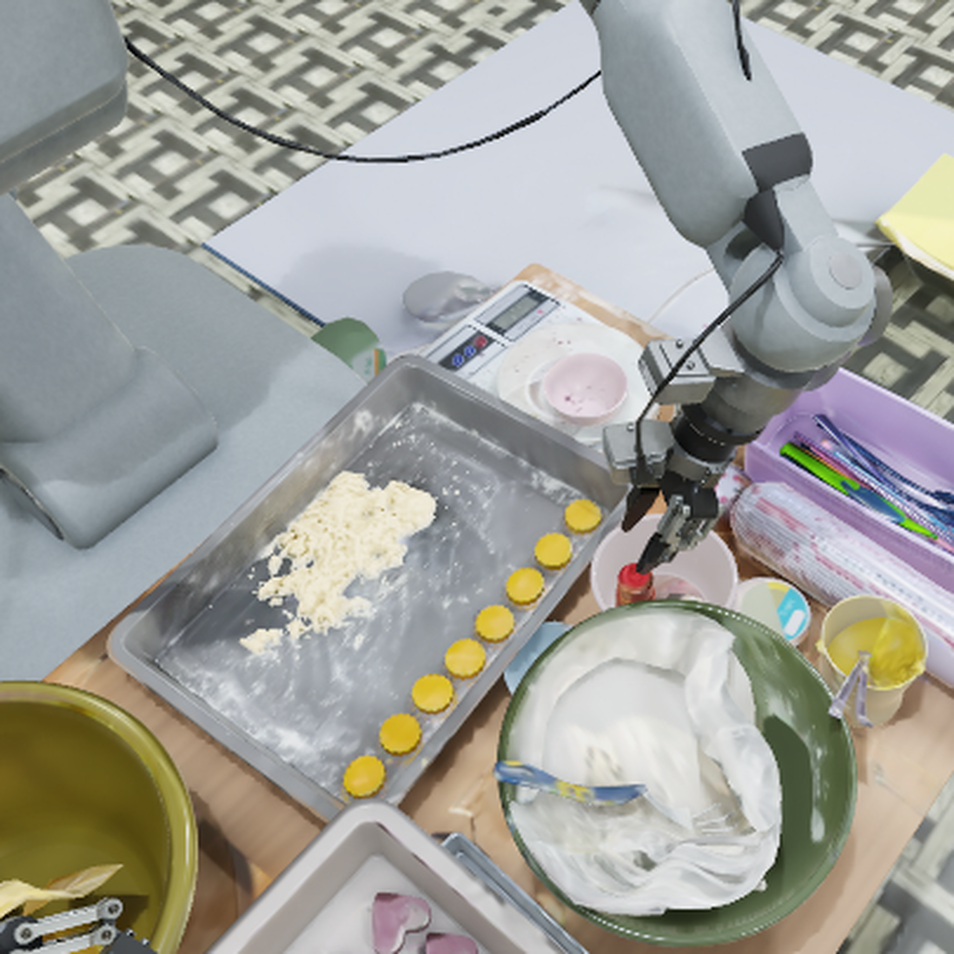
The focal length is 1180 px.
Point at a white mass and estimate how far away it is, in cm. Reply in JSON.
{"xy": [641, 667], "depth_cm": 96.7}
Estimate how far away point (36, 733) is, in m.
0.93
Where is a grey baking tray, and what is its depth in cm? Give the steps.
Position in the image: (217, 646)
Opposite edges: (228, 751), (506, 401)
Span in the image = sqrt((506 - 228)^2 + (751 - 401)^2) = 447 px
Actual span ≈ 42.4 cm
Distance = focal length * actual span / span in the image = 1180 * 42.4 / 447 = 111.9 cm
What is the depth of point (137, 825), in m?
0.95
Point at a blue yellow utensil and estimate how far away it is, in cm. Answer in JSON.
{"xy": [594, 797], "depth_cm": 89.2}
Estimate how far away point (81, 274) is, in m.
1.52
